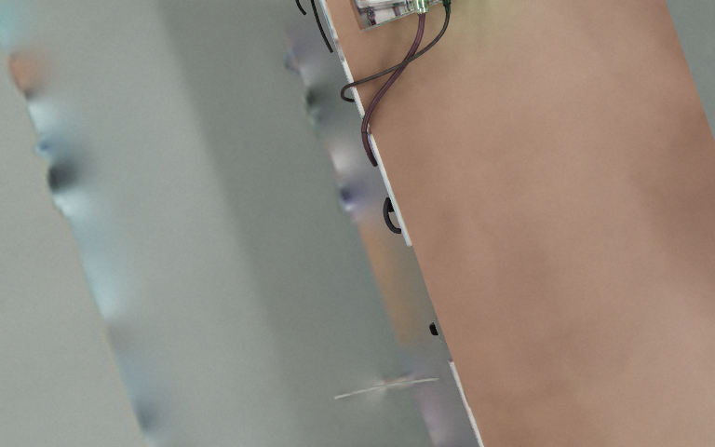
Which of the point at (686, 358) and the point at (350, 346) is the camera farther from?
the point at (350, 346)
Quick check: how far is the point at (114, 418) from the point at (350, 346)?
0.62 m
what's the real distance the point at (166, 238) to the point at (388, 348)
0.62 m
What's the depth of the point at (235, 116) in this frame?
1.95 m
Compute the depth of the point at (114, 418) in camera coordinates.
1.97 m
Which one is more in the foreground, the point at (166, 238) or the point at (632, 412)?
the point at (632, 412)
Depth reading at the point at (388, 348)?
1.96 m
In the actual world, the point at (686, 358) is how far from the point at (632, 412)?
0.12 m
